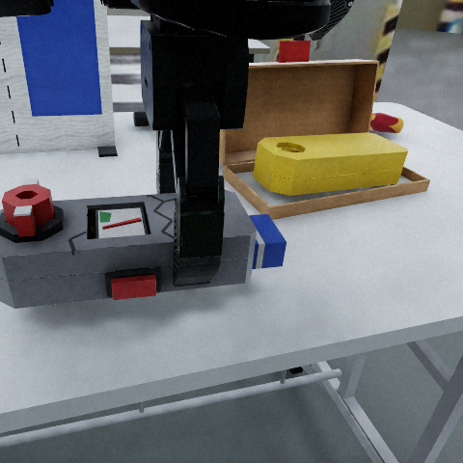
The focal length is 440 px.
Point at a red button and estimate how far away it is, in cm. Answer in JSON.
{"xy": [148, 284], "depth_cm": 30.2}
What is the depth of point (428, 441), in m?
0.731
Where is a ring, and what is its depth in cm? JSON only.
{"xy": [31, 204], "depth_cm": 28.8}
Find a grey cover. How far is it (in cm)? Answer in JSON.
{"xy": [73, 254], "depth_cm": 28.9}
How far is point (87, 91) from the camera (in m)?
0.581
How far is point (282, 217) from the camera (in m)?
0.482
